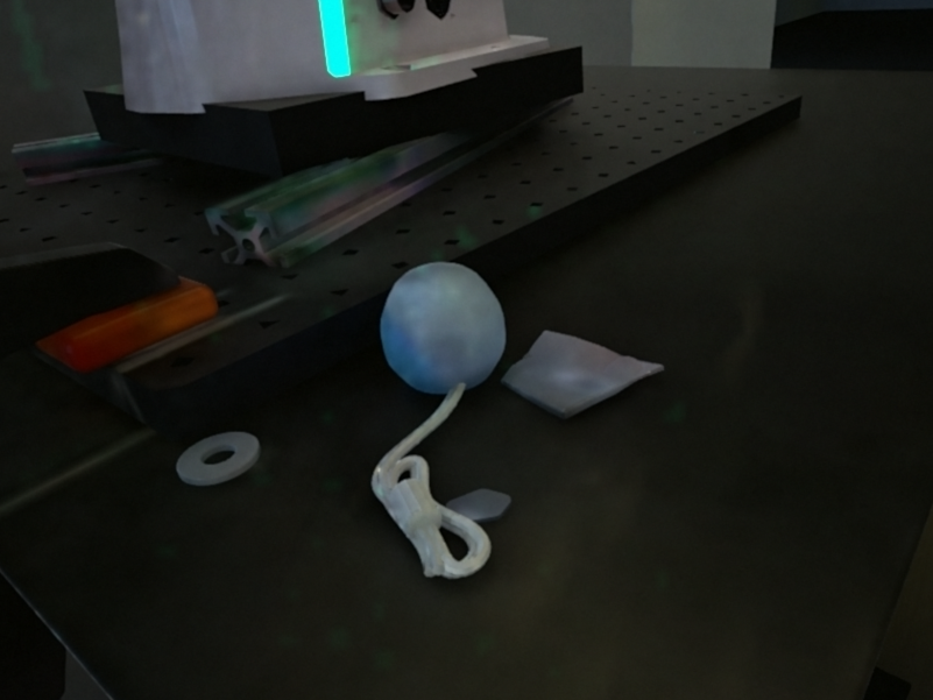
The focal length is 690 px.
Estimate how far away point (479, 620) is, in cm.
12.2
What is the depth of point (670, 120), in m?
0.42
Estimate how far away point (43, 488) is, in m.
0.16
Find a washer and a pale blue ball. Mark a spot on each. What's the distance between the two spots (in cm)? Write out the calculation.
Washer: pixel (247, 443), depth ≈ 17.0 cm
Pale blue ball: pixel (418, 325), depth ≈ 17.6 cm
Offset in the image plane ≈ 5.0 cm
Depth offset = 17.6 − 17.0 = 0.6 cm
Straight-line distance = √(offset in the image plane² + depth offset²) = √(5.0² + 0.6²) = 5.0 cm
